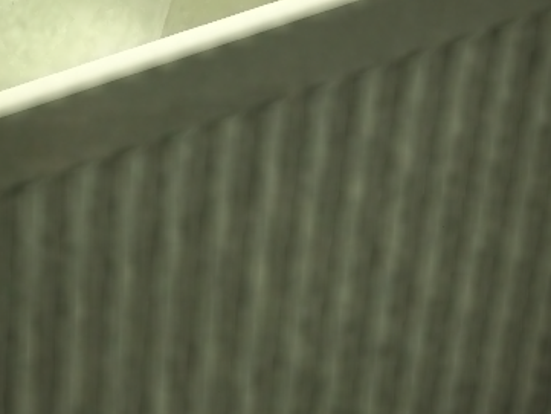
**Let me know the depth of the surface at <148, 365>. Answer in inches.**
22.0 in.

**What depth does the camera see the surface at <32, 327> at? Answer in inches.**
21.3 in.

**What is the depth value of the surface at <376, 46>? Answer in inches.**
21.0 in.

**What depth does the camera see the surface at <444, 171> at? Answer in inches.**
22.1 in.

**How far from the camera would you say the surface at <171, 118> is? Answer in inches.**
20.7 in.

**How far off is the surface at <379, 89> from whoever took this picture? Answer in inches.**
21.3 in.

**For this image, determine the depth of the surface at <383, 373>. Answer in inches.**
23.1 in.

